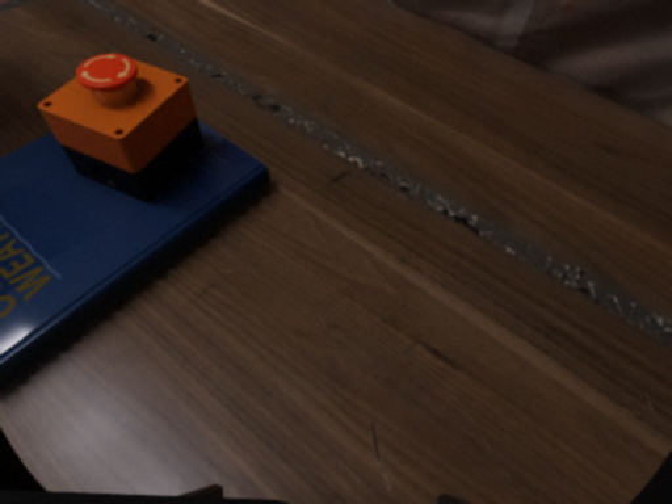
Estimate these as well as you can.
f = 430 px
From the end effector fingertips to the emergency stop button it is 26cm.
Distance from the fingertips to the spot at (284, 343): 16cm.
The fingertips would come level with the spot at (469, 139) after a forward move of 34cm.
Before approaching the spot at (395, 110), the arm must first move 6cm to the right and 11cm up.
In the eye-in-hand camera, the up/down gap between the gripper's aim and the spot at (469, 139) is 9cm up.
